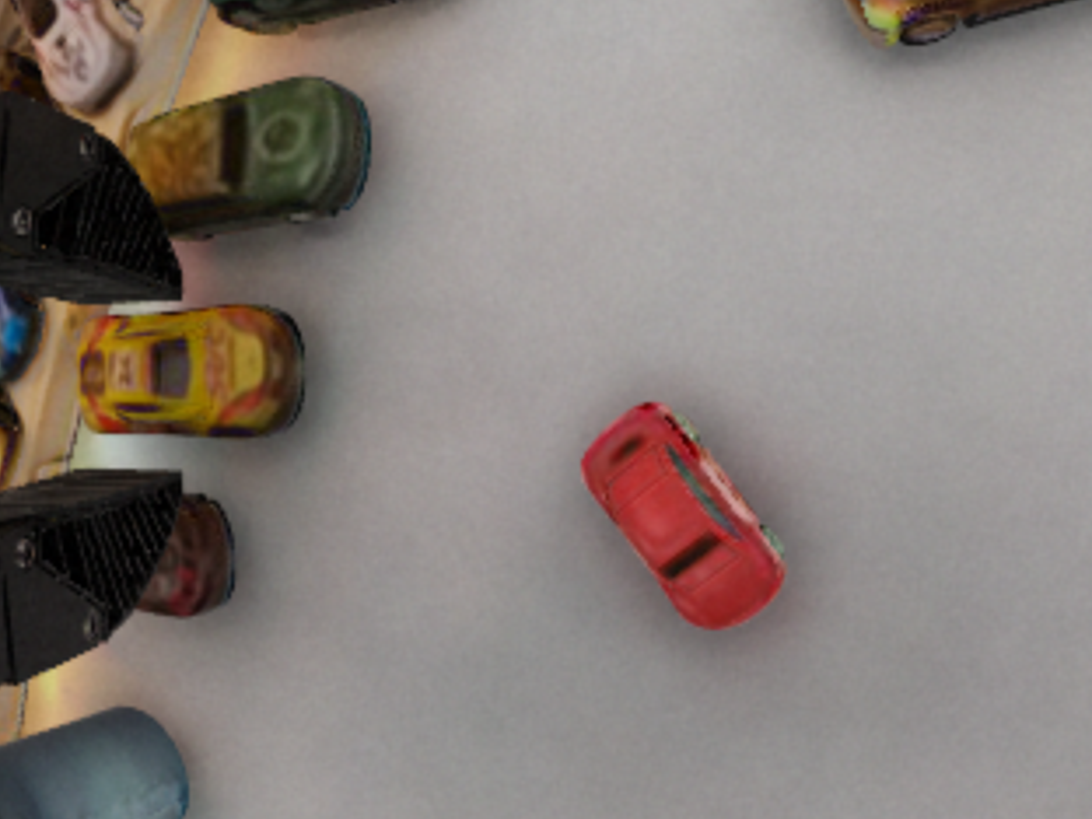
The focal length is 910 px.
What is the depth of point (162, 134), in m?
0.189
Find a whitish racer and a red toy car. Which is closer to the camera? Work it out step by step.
Whitish racer: at (75, 12), depth ≈ 19.6 cm
Red toy car: at (649, 470), depth ≈ 14.8 cm
Comparison: 14.8 < 19.6
Closer to the camera: red toy car
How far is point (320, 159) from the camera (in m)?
0.181
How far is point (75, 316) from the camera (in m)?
0.225
